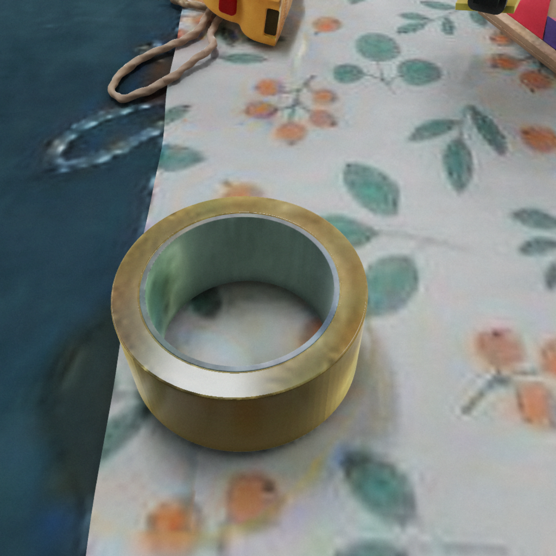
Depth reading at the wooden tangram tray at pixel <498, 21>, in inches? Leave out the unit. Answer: 17.3
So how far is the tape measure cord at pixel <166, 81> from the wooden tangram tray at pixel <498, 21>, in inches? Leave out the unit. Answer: 9.4
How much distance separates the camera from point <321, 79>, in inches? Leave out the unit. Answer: 15.9
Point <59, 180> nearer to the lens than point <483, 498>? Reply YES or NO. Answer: NO
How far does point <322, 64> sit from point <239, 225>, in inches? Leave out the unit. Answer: 7.7
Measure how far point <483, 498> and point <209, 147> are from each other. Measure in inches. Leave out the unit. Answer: 9.3
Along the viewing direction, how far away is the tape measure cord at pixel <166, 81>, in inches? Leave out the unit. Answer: 15.7
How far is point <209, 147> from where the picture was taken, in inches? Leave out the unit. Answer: 14.2
